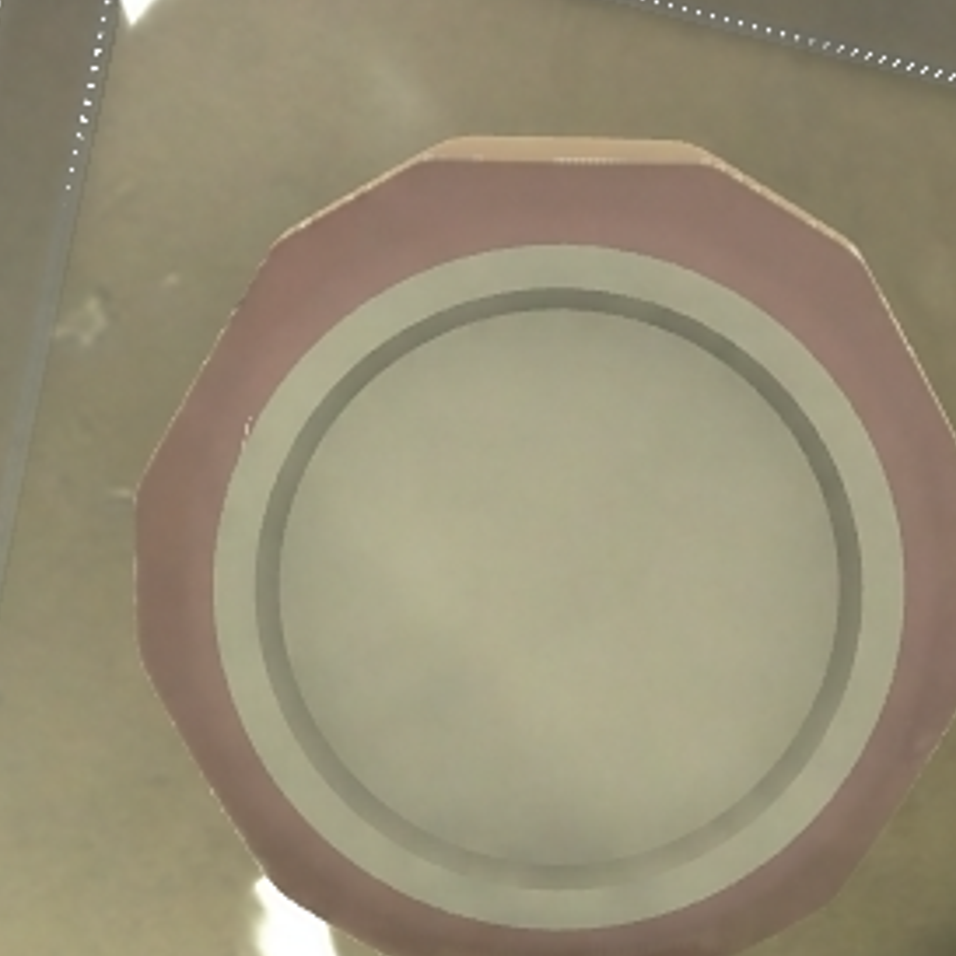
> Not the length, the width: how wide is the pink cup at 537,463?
about 6.6 cm
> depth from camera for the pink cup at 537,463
about 16.6 cm
